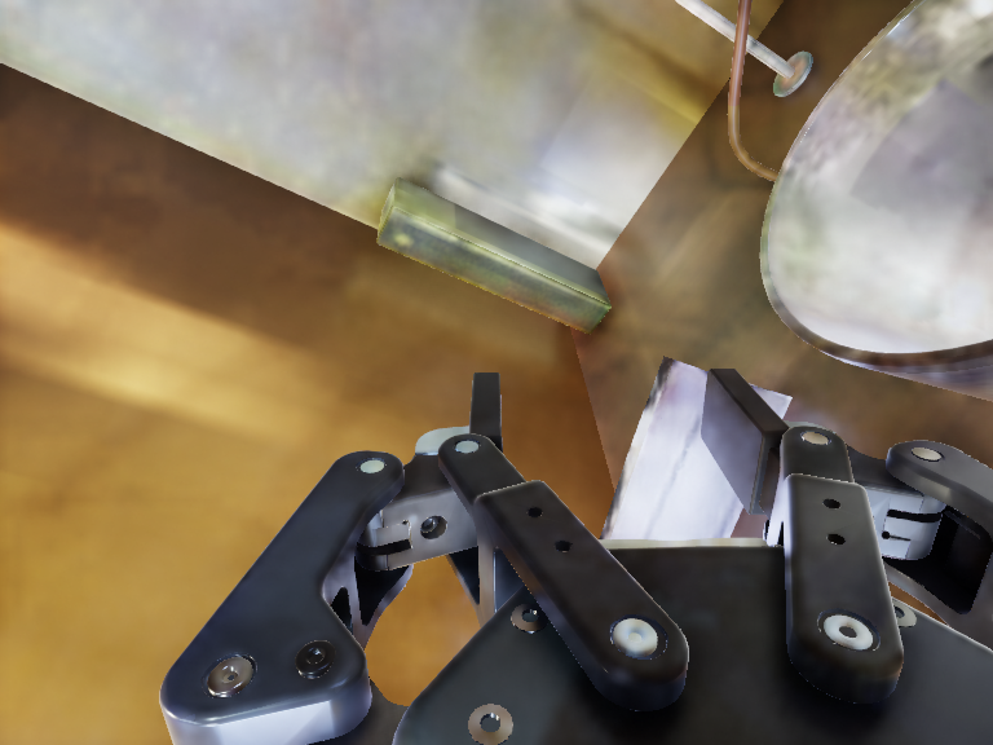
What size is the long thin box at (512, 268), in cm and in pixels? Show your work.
Actual size ≈ 12.7 cm
Edges: (382, 207), (606, 313)
Size in pixels = √((606 − 382)² + (313 − 207)²) = 248 px
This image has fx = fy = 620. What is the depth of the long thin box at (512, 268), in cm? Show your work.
Distance from the camera = focal length × actual size / size in pixels = 620 × 12.7 / 248 = 31.8 cm
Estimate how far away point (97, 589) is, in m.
0.14
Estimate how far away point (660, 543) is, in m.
0.10
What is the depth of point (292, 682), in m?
0.07
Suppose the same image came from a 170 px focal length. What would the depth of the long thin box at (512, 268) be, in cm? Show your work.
Distance from the camera = focal length × actual size / size in pixels = 170 × 12.7 / 248 = 8.7 cm
